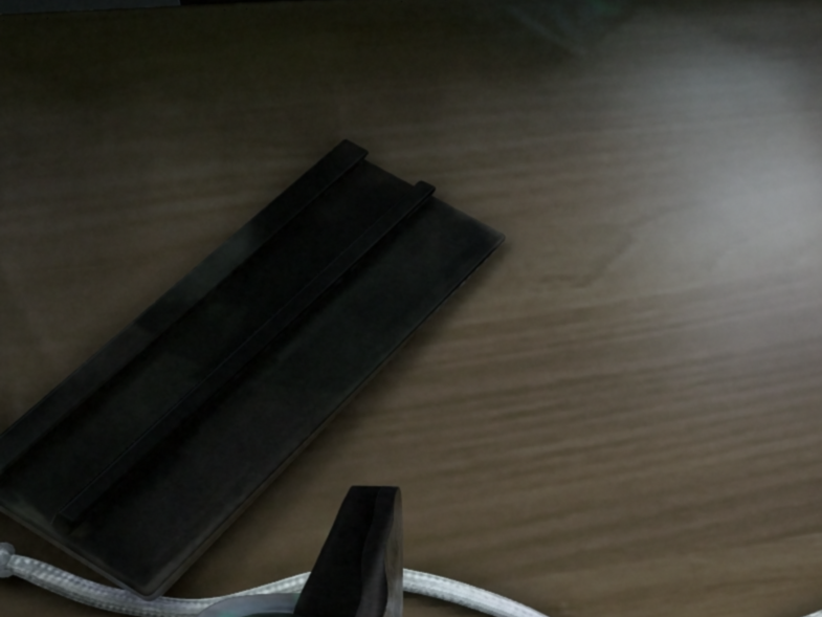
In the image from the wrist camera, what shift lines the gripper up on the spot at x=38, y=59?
17.8 centimeters to the left, 5.5 centimeters up
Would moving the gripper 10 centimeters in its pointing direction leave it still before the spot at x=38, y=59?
Yes
